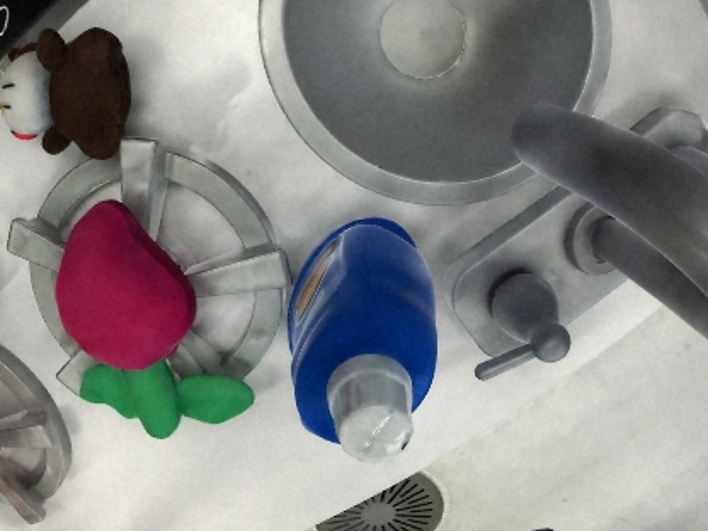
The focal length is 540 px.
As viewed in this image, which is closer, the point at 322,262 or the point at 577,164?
the point at 577,164

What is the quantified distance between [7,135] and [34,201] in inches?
1.45

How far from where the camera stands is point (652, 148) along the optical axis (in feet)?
0.32

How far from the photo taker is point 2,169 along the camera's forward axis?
233 mm

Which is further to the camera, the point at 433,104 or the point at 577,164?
the point at 433,104

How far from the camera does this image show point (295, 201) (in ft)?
0.80

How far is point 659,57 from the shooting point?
0.23 m

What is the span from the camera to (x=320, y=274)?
203mm

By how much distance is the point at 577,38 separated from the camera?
0.23 m

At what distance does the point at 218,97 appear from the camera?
8.93 inches

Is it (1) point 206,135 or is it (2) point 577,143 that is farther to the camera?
(1) point 206,135

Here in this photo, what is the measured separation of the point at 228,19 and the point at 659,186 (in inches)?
7.50

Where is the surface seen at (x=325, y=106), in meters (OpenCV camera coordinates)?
(-0.013, -0.076, 0.252)

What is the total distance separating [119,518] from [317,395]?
0.783 feet

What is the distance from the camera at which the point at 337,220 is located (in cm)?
24.7

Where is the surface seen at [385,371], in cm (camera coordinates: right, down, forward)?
(0.9, 2.9, 14.8)

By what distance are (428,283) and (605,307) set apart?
0.13m
